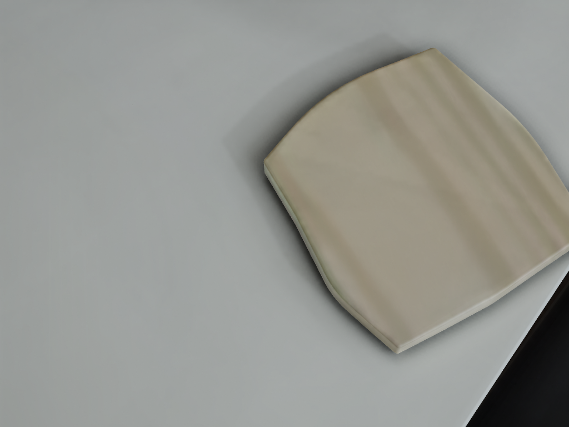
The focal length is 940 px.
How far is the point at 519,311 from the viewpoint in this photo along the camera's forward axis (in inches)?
9.39

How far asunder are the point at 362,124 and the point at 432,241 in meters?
0.037

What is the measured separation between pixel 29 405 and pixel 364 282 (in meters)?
0.090

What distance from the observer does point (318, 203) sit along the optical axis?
0.795 ft

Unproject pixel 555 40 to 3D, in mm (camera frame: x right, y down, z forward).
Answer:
(77, -49, 266)

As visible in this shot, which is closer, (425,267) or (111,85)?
(425,267)

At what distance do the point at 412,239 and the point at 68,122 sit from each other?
102mm

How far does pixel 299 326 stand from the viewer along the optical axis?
0.786 ft

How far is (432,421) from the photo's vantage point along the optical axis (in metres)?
0.230

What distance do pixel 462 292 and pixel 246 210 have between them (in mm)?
61

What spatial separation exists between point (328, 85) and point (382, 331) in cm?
7.4

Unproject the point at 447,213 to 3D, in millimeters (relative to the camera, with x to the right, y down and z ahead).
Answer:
(42, 0, 240)

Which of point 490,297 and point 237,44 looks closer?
point 490,297

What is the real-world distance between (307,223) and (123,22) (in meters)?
0.085

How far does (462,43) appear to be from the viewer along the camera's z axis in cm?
26.7

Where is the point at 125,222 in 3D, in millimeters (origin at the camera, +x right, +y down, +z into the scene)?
(-43, 2, 252)

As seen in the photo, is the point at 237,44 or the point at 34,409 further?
the point at 237,44

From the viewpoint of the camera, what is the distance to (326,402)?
0.762ft

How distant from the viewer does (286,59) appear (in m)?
0.267

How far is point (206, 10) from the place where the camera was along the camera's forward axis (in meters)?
0.274

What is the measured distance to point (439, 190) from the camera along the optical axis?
0.242 m
